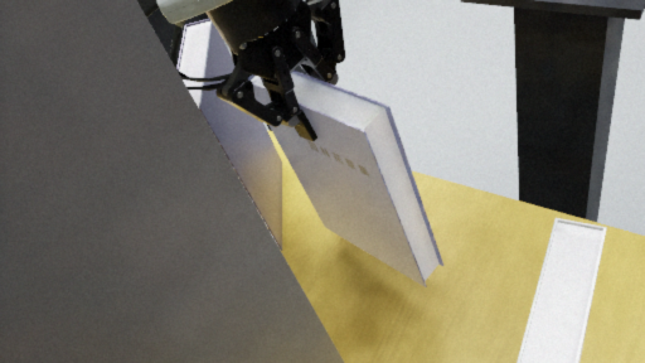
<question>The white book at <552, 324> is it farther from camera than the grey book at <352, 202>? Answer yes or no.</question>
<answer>no</answer>
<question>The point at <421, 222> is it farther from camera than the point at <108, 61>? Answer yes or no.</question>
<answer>yes</answer>
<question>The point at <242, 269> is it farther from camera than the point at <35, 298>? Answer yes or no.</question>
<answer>yes</answer>
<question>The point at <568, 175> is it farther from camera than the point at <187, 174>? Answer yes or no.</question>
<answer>yes</answer>
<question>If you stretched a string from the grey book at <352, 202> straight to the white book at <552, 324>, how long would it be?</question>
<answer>About 27.5 cm apart.</answer>
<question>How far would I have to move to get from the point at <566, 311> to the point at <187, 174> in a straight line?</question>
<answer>Roughly 27.1 cm in a straight line.</answer>
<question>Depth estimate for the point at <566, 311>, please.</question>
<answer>About 39.5 cm.</answer>
